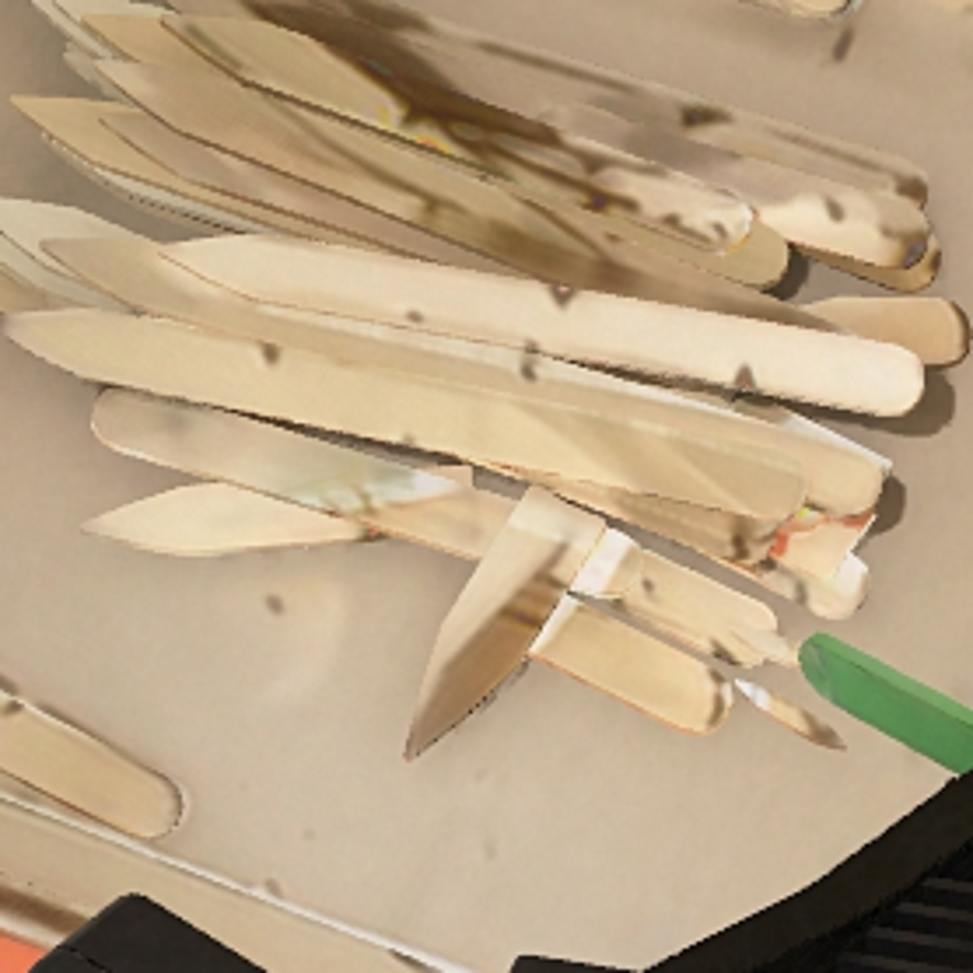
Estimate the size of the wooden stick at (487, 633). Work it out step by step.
True size ~ 4.3 cm
Opposite edges: (406, 762), (570, 504)
Size in pixels = sqrt((570 - 406)**2 + (762 - 504)**2) = 306 px
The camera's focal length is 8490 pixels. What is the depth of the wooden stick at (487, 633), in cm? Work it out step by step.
Distance = focal length * true size / size in pixels = 8490 * 4.3 / 306 = 119.3 cm
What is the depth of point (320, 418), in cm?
116.2
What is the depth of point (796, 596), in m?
1.168
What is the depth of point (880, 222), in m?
1.187
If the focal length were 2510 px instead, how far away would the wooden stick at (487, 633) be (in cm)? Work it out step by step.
Distance = focal length * true size / size in pixels = 2510 * 4.3 / 306 = 35.3 cm
